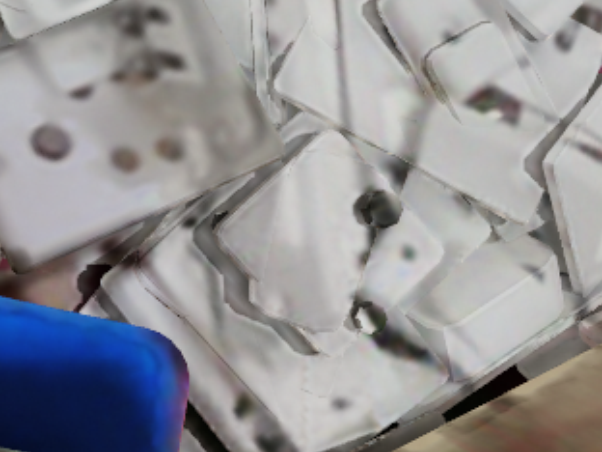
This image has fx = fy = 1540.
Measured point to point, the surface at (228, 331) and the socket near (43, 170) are 4.9 cm apart.
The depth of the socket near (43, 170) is 28.3 cm.
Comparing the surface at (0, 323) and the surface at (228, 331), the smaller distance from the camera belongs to the surface at (0, 323).
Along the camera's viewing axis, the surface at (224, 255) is 30.3 cm out.
